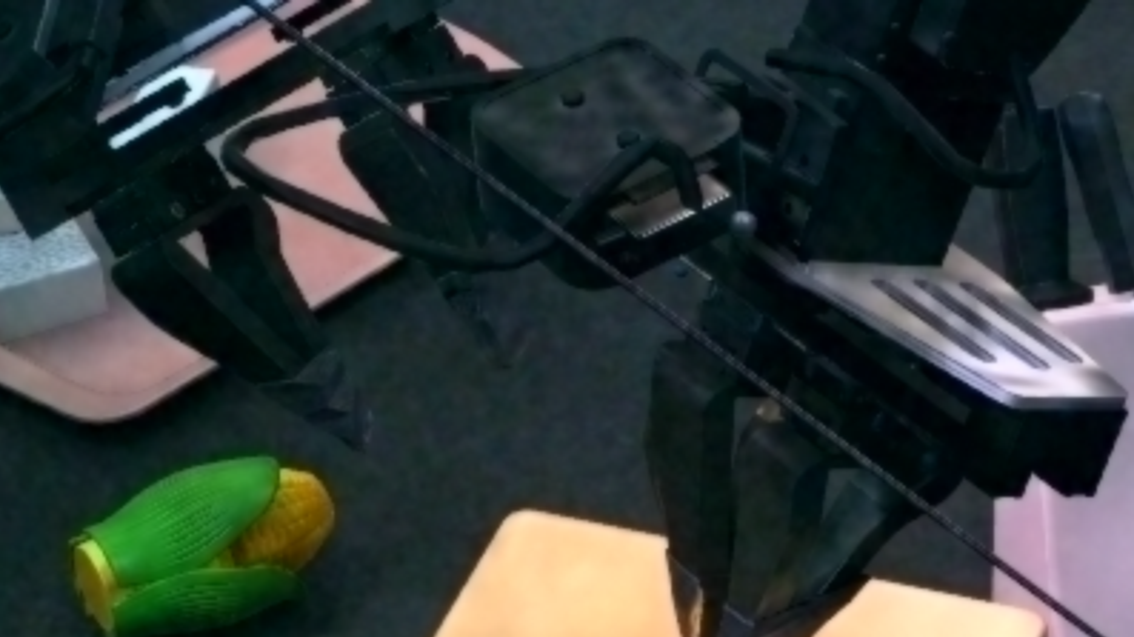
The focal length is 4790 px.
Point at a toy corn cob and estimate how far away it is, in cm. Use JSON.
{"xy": [175, 515], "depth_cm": 137.8}
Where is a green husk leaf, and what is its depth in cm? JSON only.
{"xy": [201, 589], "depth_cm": 137.9}
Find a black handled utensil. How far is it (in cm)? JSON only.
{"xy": [1104, 207], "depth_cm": 130.4}
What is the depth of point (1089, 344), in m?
1.299
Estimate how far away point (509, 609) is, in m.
1.245
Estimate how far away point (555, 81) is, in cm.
104.6
